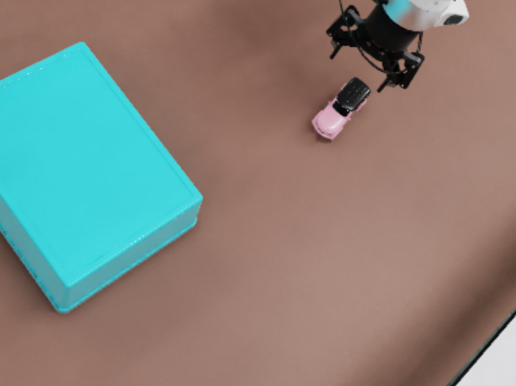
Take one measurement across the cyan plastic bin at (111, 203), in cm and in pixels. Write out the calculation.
True span ≈ 32.6 cm
Edges: (5, 78), (137, 265)
Apparent span = √((137 - 5)² + (265 - 78)²) = 229 px
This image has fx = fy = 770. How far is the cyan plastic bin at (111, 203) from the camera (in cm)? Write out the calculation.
Distance = focal length × true span / apparent span = 770 × 32.6 / 229 = 109.6 cm
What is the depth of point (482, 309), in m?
1.299
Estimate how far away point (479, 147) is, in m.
1.445
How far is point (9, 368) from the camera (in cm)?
103.6
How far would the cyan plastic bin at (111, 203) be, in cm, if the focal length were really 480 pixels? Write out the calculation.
Distance = focal length × true span / apparent span = 480 × 32.6 / 229 = 68.3 cm
